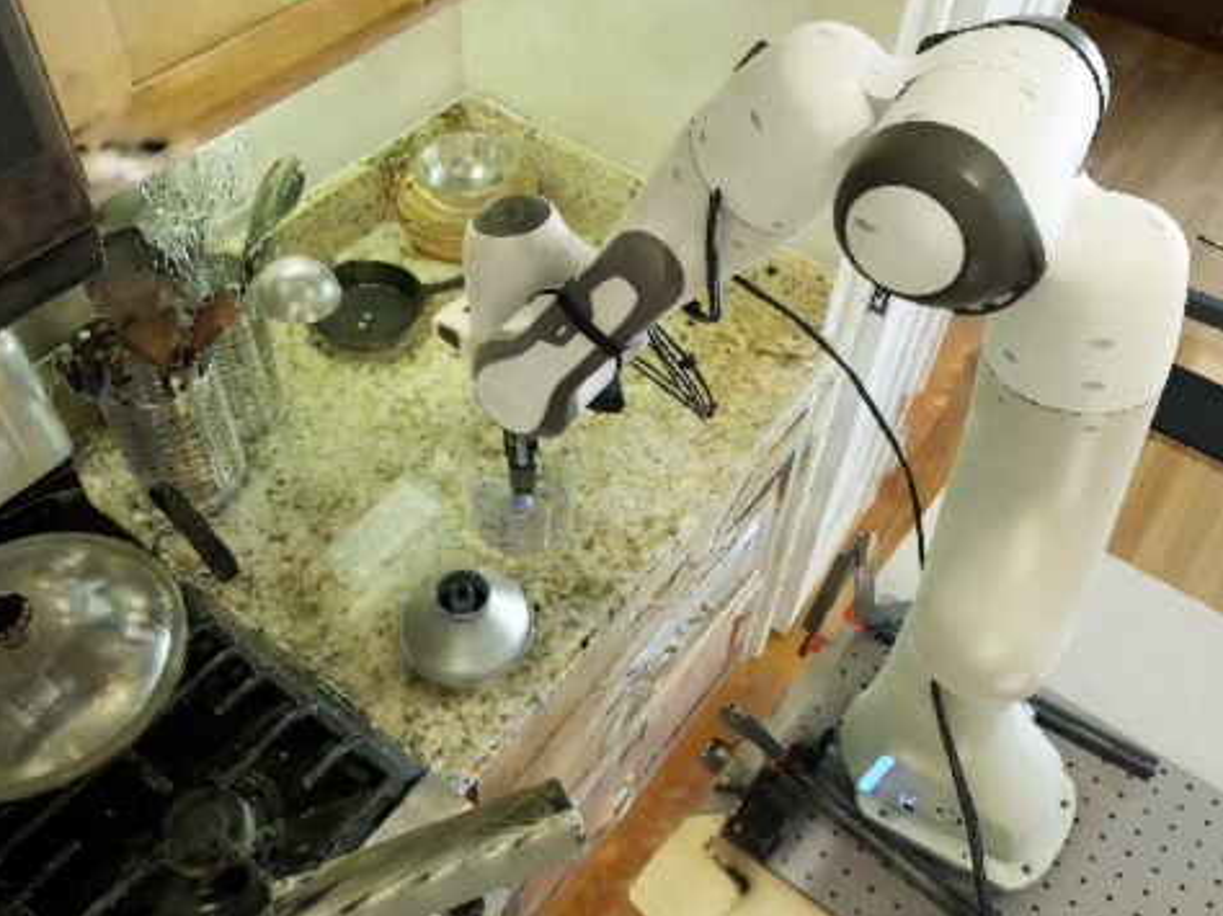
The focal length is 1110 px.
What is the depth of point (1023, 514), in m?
0.725
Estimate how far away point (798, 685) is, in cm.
115.6
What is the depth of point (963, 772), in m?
0.929
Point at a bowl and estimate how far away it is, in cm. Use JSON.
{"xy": [465, 158], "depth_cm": 152.2}
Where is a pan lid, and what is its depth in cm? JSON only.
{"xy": [55, 625], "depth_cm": 98.2}
